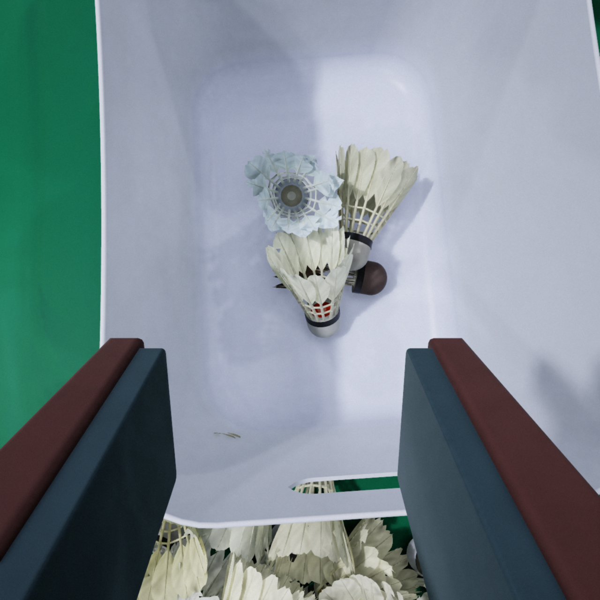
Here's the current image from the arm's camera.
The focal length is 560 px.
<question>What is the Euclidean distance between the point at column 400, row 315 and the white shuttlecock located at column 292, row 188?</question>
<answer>0.129 metres.</answer>
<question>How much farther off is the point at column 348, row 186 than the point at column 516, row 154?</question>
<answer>0.082 metres.</answer>
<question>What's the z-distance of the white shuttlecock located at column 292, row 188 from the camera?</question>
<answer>0.426 metres.</answer>
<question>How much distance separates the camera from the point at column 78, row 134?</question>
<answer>0.470 metres.</answer>
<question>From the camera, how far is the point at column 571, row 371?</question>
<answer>0.287 metres.</answer>
